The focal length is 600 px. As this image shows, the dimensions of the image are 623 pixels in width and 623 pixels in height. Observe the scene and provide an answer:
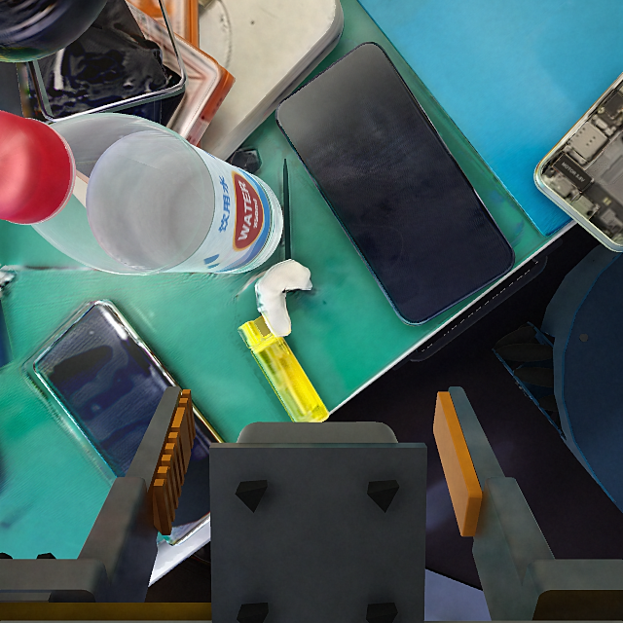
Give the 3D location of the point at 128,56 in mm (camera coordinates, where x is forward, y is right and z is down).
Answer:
(322, -98, -135)

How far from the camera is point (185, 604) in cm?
9.9

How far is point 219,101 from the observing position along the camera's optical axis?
0.341 metres

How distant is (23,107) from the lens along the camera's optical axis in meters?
0.319

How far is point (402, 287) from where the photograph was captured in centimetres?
36.6

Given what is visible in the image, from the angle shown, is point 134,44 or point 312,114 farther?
point 312,114

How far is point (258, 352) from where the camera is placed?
0.386 meters

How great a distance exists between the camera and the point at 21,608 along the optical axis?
3.89 inches

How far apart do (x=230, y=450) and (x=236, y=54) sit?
0.341 m

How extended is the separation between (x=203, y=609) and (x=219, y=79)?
0.288m

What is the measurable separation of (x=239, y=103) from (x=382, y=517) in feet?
1.093

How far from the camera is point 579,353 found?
2.925 ft

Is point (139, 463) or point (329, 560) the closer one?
point (329, 560)

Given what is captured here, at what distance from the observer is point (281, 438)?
8.4 cm

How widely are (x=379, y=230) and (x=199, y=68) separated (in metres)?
0.137

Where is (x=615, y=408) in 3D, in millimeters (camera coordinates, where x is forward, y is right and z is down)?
(886, 445, 142)

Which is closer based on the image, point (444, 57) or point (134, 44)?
point (134, 44)
